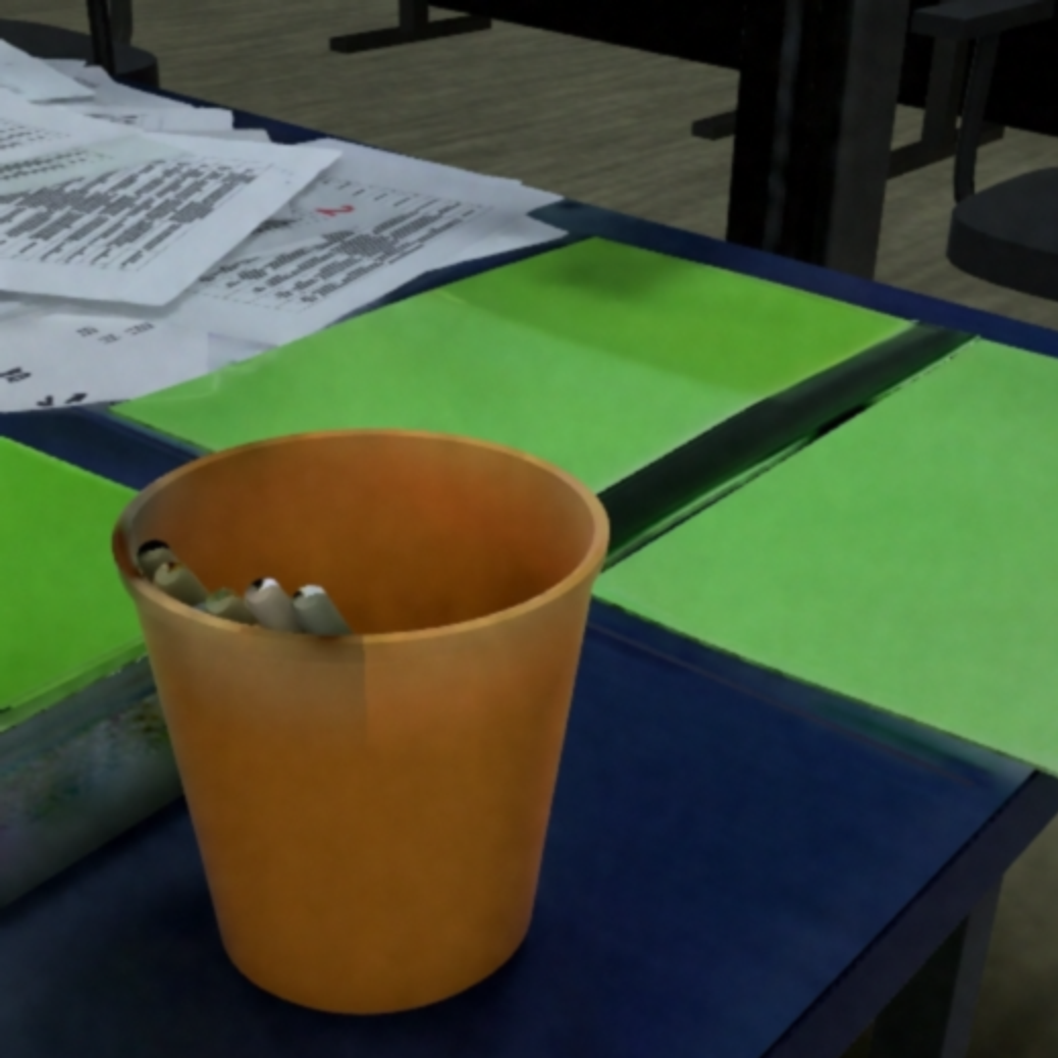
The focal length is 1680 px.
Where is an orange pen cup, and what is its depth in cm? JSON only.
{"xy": [361, 824], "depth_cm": 39.3}
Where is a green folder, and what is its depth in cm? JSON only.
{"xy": [995, 541], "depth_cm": 69.7}
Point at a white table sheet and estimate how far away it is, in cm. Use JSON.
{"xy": [168, 217], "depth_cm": 98.9}
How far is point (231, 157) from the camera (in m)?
1.109
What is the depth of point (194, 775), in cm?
40.3
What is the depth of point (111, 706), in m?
0.492
